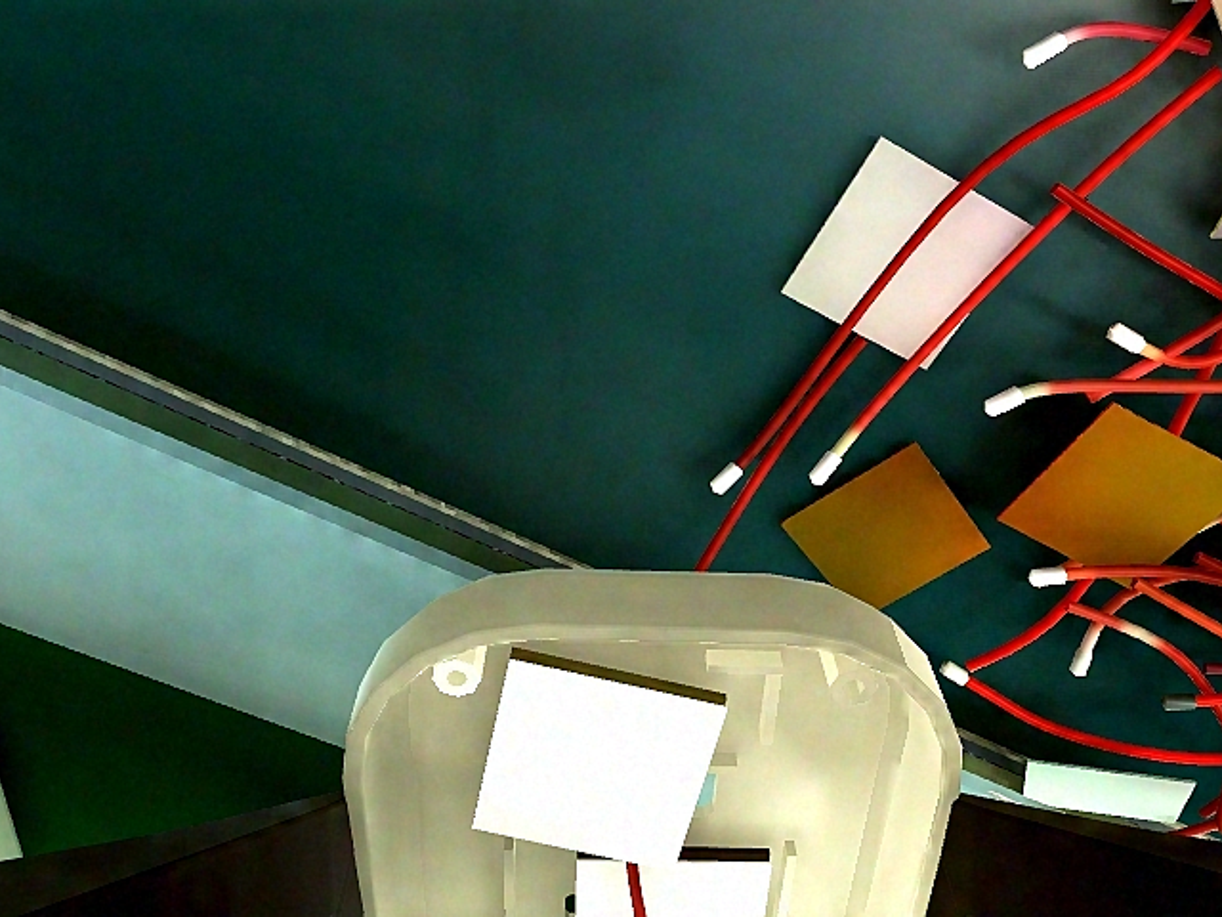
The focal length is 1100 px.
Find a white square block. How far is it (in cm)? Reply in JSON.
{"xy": [541, 786], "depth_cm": 10.5}
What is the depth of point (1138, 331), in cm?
13.7
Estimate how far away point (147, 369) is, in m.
0.140
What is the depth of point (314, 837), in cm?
9.0
